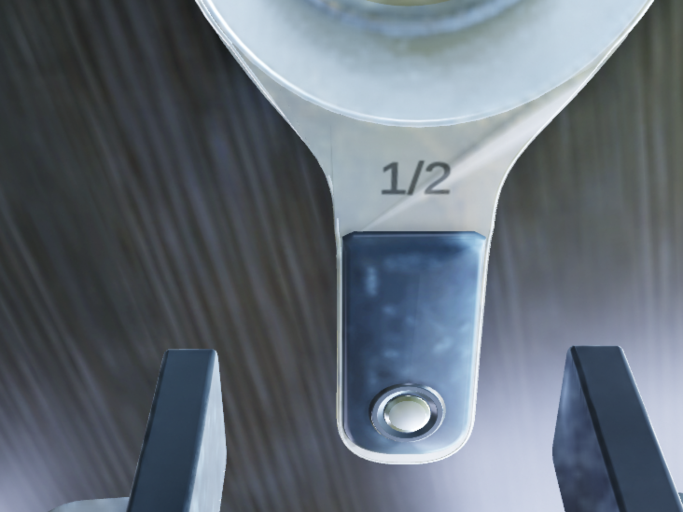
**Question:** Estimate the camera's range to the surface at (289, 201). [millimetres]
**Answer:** About 194 millimetres.

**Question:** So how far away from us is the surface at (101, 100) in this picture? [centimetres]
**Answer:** About 18.2 centimetres.

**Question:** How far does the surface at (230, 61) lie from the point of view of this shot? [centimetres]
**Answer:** About 17.8 centimetres.

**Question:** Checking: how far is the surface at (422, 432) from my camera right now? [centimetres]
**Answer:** About 17.4 centimetres.

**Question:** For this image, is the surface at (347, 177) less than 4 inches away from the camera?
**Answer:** No.

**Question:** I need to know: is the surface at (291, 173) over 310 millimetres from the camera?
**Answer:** No.

